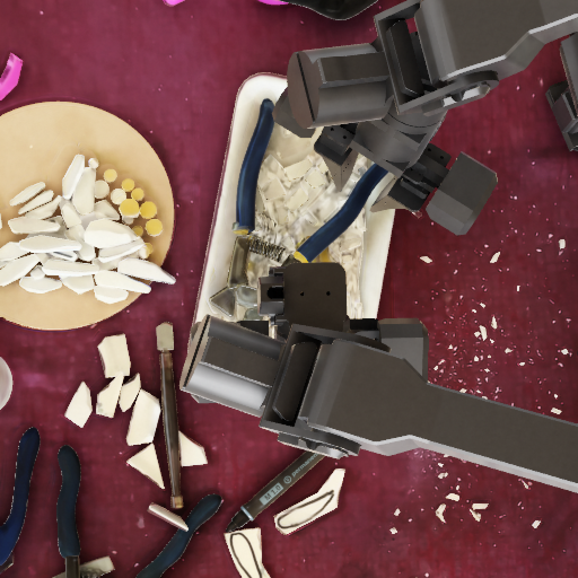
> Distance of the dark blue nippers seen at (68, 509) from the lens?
1.20 metres
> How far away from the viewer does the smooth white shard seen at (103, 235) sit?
1.24 metres
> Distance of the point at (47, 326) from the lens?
1.24 metres
